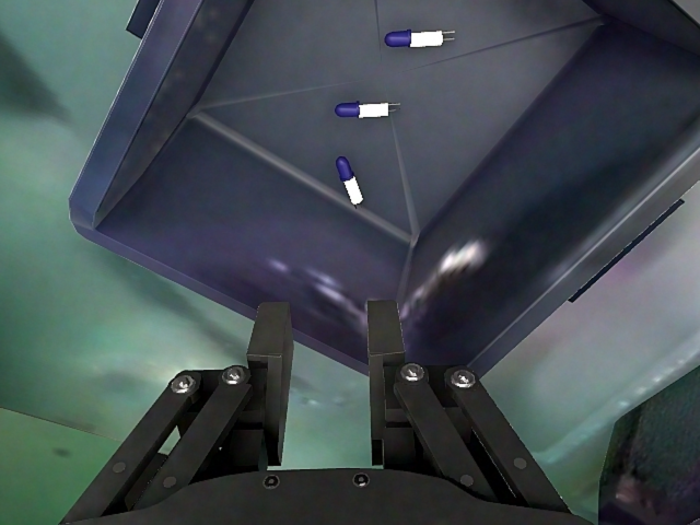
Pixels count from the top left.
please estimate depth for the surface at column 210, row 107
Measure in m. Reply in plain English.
The surface at column 210, row 107 has a depth from the camera of 0.216 meters.
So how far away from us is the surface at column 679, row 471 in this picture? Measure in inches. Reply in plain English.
The surface at column 679, row 471 lies at roughly 10.4 inches from the camera.
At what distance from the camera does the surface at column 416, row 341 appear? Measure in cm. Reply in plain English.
From the lens, the surface at column 416, row 341 is about 21.7 centimeters away.
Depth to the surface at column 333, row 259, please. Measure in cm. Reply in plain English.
From the viewpoint of this photo, the surface at column 333, row 259 is 22.9 centimeters away.
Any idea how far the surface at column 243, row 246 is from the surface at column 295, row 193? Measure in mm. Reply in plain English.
From the surface at column 243, row 246 to the surface at column 295, row 193 it is 31 millimeters.
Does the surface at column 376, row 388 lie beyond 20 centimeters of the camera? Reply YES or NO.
NO.
